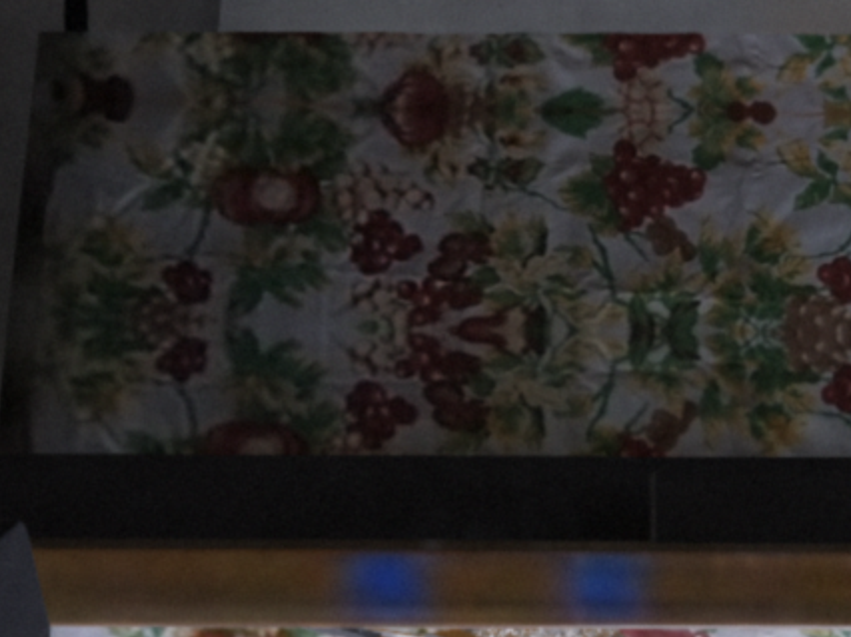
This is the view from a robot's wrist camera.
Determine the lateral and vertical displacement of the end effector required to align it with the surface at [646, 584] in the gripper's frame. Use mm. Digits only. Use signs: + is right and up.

(+24, -215)

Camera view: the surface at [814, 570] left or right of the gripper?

right

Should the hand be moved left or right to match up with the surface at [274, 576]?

left

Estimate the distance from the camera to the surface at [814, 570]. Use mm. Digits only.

426

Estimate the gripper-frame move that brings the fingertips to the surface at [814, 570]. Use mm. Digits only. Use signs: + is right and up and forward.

(+78, -212, +235)

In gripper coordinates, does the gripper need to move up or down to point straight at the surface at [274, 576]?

down

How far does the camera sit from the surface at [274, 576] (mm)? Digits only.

424

